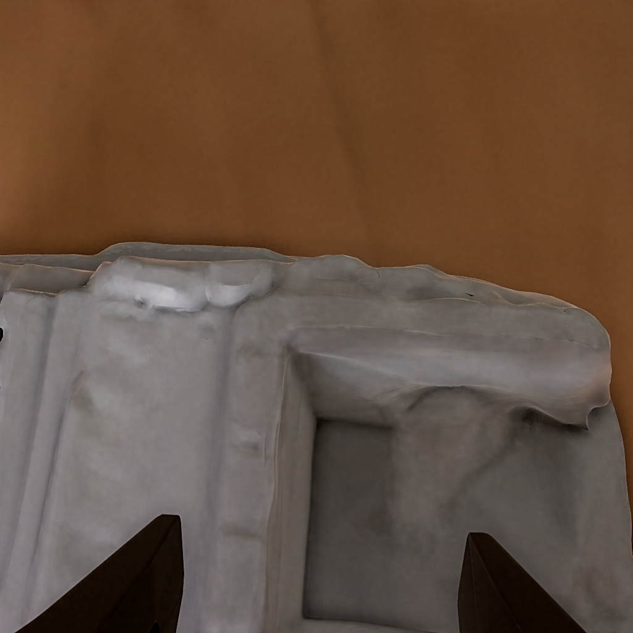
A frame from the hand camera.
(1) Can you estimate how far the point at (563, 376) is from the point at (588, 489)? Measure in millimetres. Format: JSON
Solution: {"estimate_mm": 51}
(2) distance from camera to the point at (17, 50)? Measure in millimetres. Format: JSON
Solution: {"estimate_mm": 268}
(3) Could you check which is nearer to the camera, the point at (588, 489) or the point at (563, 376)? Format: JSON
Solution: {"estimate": "point at (563, 376)"}
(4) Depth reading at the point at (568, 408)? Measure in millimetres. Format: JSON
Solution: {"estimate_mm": 194}
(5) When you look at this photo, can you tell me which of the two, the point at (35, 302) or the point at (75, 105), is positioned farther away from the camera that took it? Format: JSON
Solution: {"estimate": "point at (75, 105)"}
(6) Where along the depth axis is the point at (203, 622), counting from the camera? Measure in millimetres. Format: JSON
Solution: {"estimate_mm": 129}
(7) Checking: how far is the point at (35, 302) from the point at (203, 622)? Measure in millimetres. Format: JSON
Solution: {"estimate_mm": 74}
